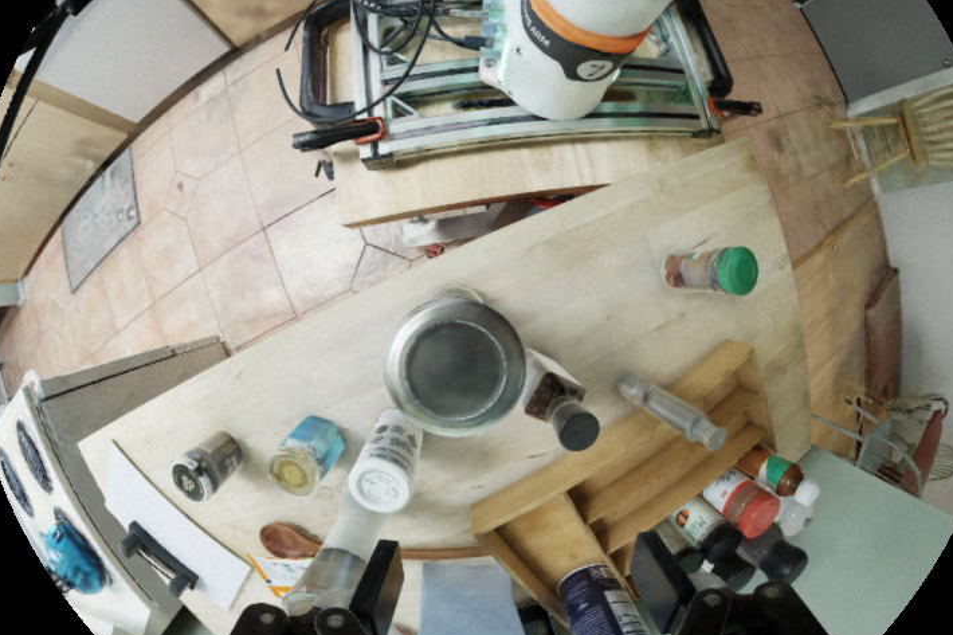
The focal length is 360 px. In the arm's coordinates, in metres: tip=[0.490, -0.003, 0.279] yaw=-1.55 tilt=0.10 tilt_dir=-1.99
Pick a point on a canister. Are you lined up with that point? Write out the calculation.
Canister: at (607, 618)
Going straight down, the gripper lands at: (479, 378)
Error right in the image ≈ 0.132 m
Error up in the image ≈ -0.271 m
Image right, in the arm's axes = (cos(yaw), sin(yaw)) = (cos(-1.55), sin(-1.55)) = (0.021, -1.000)
Image up, in the arm's axes = (-sin(yaw), cos(yaw)) = (1.000, 0.021)
Move = error right · image right + error up · image up = 0.132 · (0.021, -1.000) + (-0.271) · (1.000, 0.021) = (-0.268, -0.138) m
Goal = tip + move = (0.490, -0.003) + (-0.268, -0.138) = (0.222, -0.141) m
Length of the move = √((-0.268)² + (-0.138)²) = 0.301 m
Lined up (within 0.02 m)? 0.301 ≥ 0.02, so no
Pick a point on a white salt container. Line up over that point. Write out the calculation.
White salt container: at (384, 469)
Going straight down, the gripper lands at: (479, 378)
Error right in the image ≈ -0.076 m
Error up in the image ≈ -0.038 m
Image right, in the arm's axes = (cos(yaw), sin(yaw)) = (cos(-1.55), sin(-1.55)) = (0.021, -1.000)
Image up, in the arm's axes = (-sin(yaw), cos(yaw)) = (1.000, 0.021)
Move = error right · image right + error up · image up = -0.076 · (0.021, -1.000) + (-0.038) · (1.000, 0.021) = (-0.040, 0.075) m
Goal = tip + move = (0.490, -0.003) + (-0.040, 0.075) = (0.450, 0.072) m
Length of the move = √((-0.040)² + 0.075²) = 0.085 m
Already lined up (within 0.02 m)? 0.085 ≥ 0.02, so no
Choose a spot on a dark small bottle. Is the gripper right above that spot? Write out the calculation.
Dark small bottle: at (546, 399)
Going straight down, the gripper lands at: (479, 378)
Error right in the image ≈ 0.042 m
Error up in the image ≈ 0.014 m (measured in the arm's xy plane; from this camera angle, the point appears below the landing spot)
Image right, in the arm's axes = (cos(yaw), sin(yaw)) = (cos(-1.55), sin(-1.55)) = (0.021, -1.000)
Image up, in the arm's axes = (-sin(yaw), cos(yaw)) = (1.000, 0.021)
Move = error right · image right + error up · image up = 0.042 · (0.021, -1.000) + 0.014 · (1.000, 0.021) = (0.015, -0.042) m
Goal = tip + move = (0.490, -0.003) + (0.015, -0.042) = (0.505, -0.045) m
Length of the move = √(0.015² + (-0.042)²) = 0.045 m
Lined up (within 0.02 m)? 0.045 ≥ 0.02, so no
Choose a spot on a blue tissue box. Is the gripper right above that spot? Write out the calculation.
Blue tissue box: at (450, 619)
Going straight down, the gripper lands at: (479, 378)
Error right in the image ≈ -0.038 m
Error up in the image ≈ -0.252 m
Image right, in the arm's axes = (cos(yaw), sin(yaw)) = (cos(-1.55), sin(-1.55)) = (0.021, -1.000)
Image up, in the arm's axes = (-sin(yaw), cos(yaw)) = (1.000, 0.021)
Move = error right · image right + error up · image up = -0.038 · (0.021, -1.000) + (-0.252) · (1.000, 0.021) = (-0.253, 0.033) m
Goal = tip + move = (0.490, -0.003) + (-0.253, 0.033) = (0.237, 0.030) m
Length of the move = √((-0.253)² + 0.033²) = 0.255 m
Lined up (within 0.02 m)? 0.255 ≥ 0.02, so no
